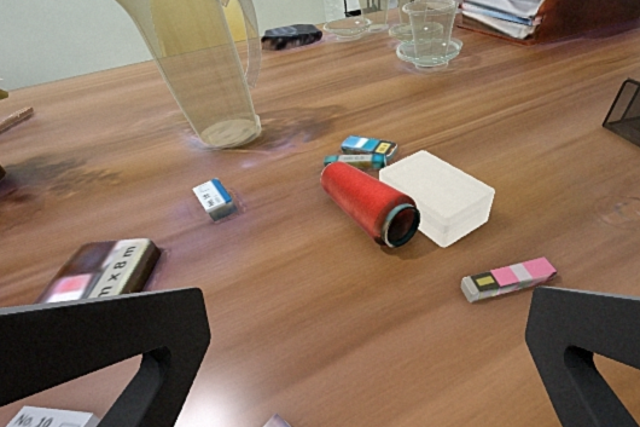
If you want to line up with the pitcher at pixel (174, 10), is it a left or a right move?
left
how far ahead of the gripper tips is the red cylinder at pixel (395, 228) along its axis
[m]
0.211 m
How far apart sideways are the gripper tips and the red cylinder, and in what direction? [m]
right 0.024 m
how far do the fingers have to go forward to get to the pitcher
[m]
0.335 m
In the wrist-mounted camera's picture, how far above or below the tool's aim does the pitcher appear? [m]
up 0.162 m
